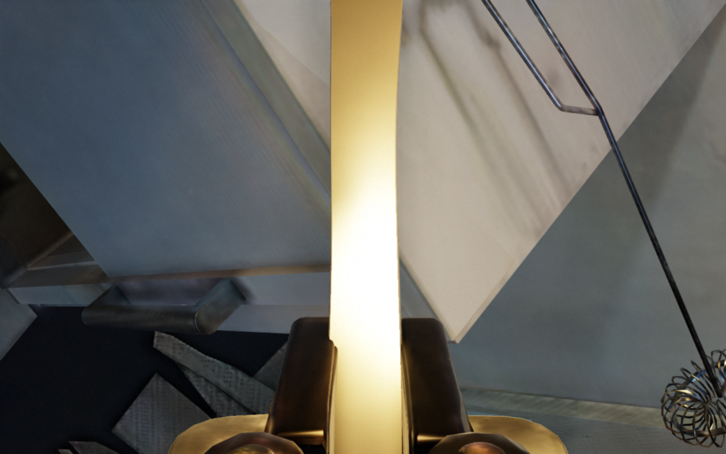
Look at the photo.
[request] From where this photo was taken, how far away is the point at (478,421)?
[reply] ~10.2 centimeters
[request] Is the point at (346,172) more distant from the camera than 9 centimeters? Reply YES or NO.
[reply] YES
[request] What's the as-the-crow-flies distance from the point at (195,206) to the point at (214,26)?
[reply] ~13.1 centimeters
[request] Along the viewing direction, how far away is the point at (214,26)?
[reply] ~31.0 centimeters
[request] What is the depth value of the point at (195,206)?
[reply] ~41.9 centimeters
